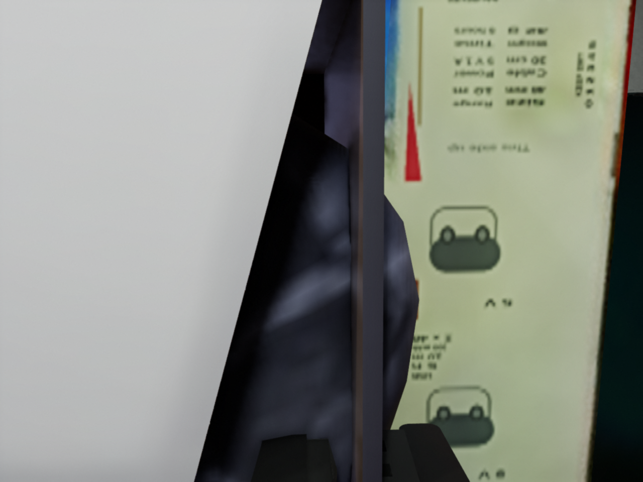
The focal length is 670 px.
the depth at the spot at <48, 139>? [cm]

4.4 centimetres

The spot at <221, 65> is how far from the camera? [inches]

1.7 inches

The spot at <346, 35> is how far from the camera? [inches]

2.4 inches

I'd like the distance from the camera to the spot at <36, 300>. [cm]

4.6 centimetres

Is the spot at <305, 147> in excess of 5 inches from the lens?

nope

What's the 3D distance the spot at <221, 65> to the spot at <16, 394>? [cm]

2.7 centimetres

